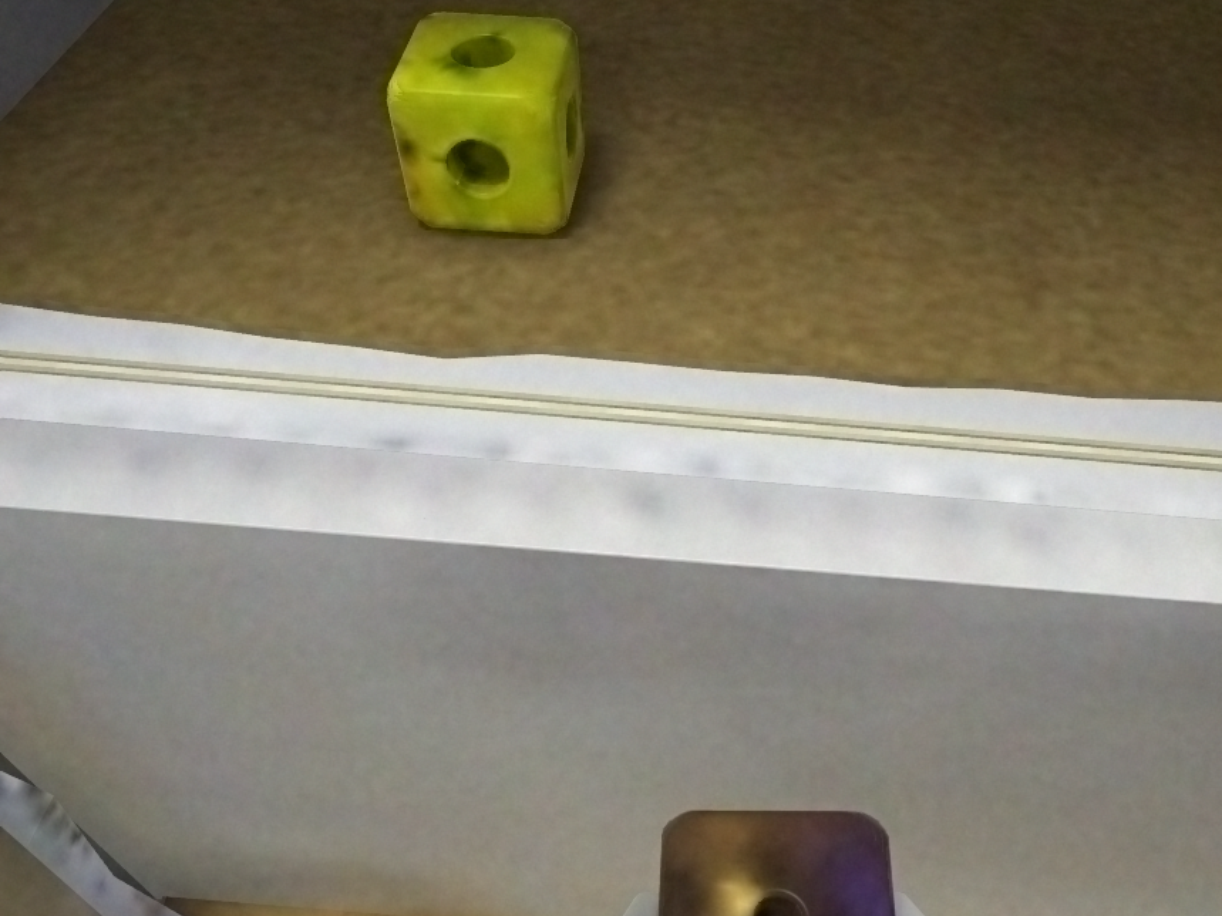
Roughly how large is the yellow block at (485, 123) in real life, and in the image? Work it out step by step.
True size ≈ 4.9 cm
Edge pixels: (479, 230), (492, 14)
Size in the image = √((492 - 479)² + (230 - 14)²) = 216 px
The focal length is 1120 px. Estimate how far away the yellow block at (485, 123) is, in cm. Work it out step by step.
Depth = focal length · true size / size in the image = 1120 · 4.9 / 216 = 25.4 cm
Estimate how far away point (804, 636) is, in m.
0.22
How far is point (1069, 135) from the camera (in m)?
0.30
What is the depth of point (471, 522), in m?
0.21
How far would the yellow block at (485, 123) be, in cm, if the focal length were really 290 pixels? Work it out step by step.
Depth = focal length · true size / size in the image = 290 · 4.9 / 216 = 6.6 cm
